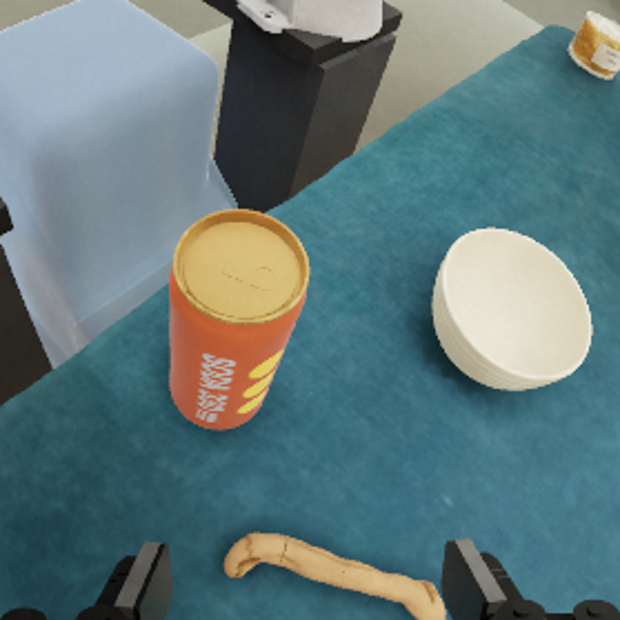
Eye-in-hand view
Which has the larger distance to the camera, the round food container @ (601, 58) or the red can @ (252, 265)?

The round food container.

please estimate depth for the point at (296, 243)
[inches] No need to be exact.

9 inches.

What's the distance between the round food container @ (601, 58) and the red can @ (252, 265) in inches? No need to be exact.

28 inches.

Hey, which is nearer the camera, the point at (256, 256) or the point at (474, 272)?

The point at (256, 256).

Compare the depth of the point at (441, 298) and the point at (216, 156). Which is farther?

The point at (216, 156).

